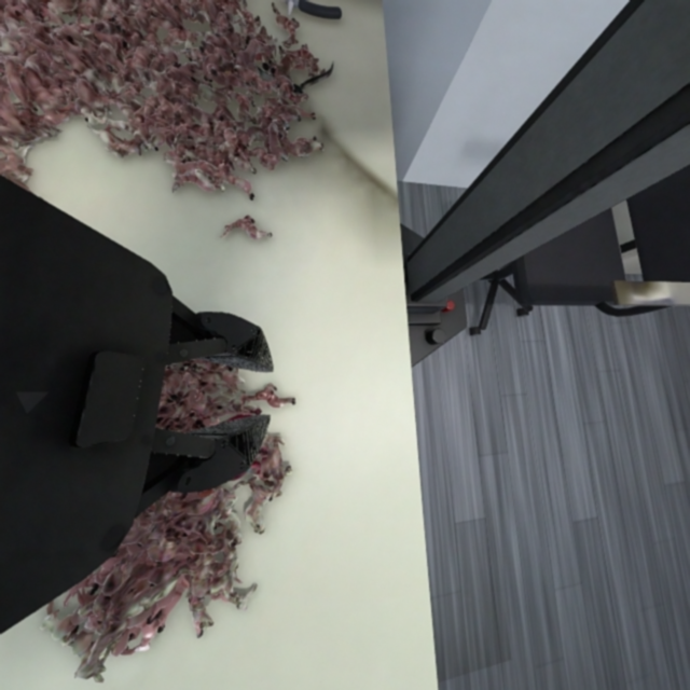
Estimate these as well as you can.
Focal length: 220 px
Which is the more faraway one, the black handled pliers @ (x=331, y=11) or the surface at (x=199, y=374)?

The black handled pliers @ (x=331, y=11).

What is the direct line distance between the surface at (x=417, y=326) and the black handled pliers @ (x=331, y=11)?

Around 68.2 cm.

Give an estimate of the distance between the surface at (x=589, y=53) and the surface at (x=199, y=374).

Around 54.1 cm.

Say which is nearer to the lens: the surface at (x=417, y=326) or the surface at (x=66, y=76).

The surface at (x=66, y=76).

